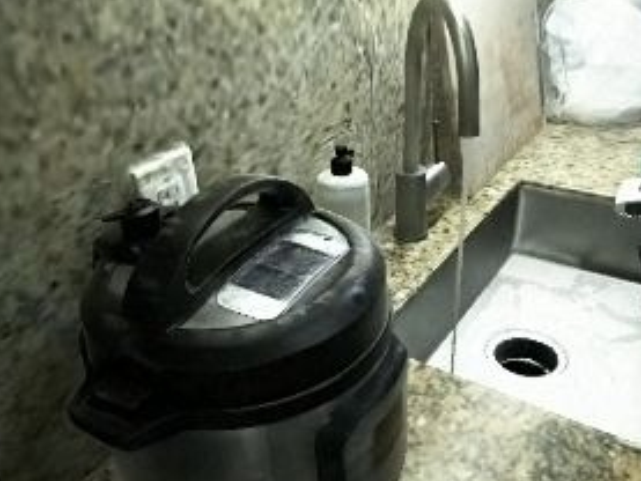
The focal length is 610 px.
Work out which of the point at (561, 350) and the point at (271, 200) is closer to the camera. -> point at (271, 200)
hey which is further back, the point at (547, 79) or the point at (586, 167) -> point at (547, 79)
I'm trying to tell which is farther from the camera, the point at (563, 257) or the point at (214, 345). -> point at (563, 257)
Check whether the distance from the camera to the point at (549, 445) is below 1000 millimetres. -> yes
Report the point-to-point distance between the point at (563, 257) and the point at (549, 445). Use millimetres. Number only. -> 592
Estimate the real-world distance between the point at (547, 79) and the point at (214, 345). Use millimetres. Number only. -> 1178
